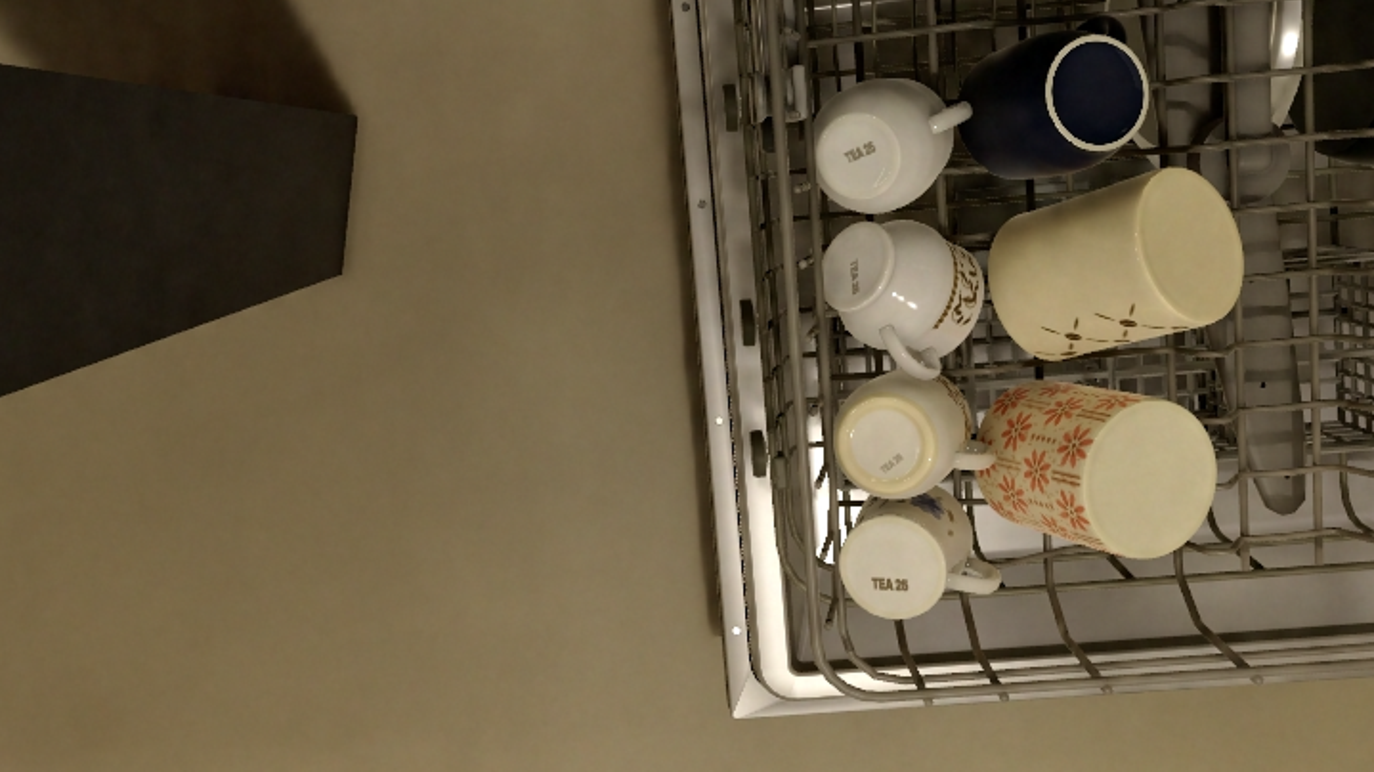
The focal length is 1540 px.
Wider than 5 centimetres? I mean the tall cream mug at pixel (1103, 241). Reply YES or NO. YES
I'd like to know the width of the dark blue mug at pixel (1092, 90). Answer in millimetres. about 96 millimetres
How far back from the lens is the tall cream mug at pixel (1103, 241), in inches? about 29.0 inches
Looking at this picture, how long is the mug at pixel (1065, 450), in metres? about 0.120 metres
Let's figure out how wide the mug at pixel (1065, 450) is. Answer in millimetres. about 78 millimetres
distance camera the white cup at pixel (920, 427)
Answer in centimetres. about 76.4 centimetres
